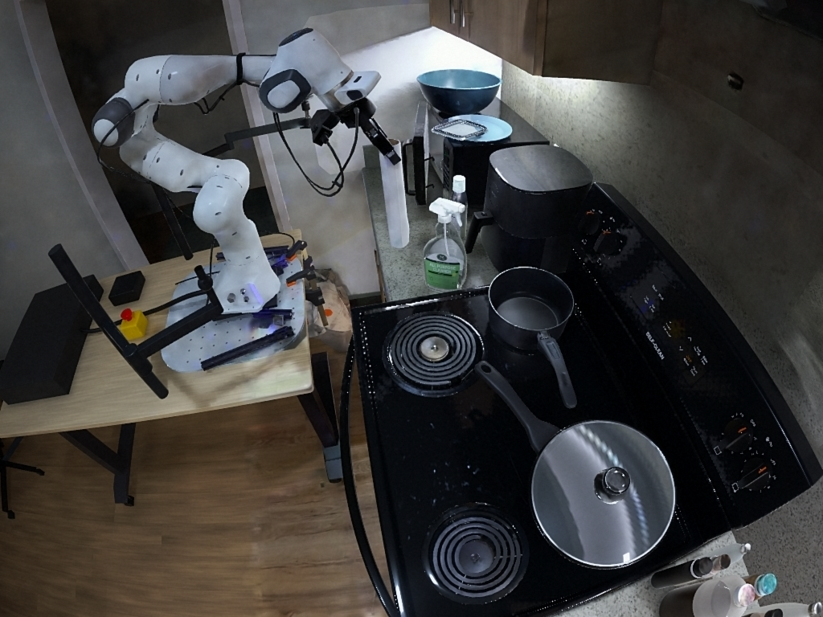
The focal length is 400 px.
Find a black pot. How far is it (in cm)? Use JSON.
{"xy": [518, 304], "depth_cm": 95.1}
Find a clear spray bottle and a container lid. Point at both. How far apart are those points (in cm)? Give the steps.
Clear spray bottle: at (450, 246), depth ≈ 97.1 cm
Container lid: at (467, 130), depth ≈ 116.3 cm
Gap across the image ≈ 41.1 cm
Depth gap = 116.3 - 97.1 = 19.2 cm
Distance = √(gap across the image² + depth gap²) = √(41.1² + 19.2²) = 45.4 cm
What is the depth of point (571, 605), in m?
0.498
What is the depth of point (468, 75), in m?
1.331
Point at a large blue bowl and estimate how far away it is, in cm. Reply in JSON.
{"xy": [464, 98], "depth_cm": 116.3}
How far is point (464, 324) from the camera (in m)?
0.938
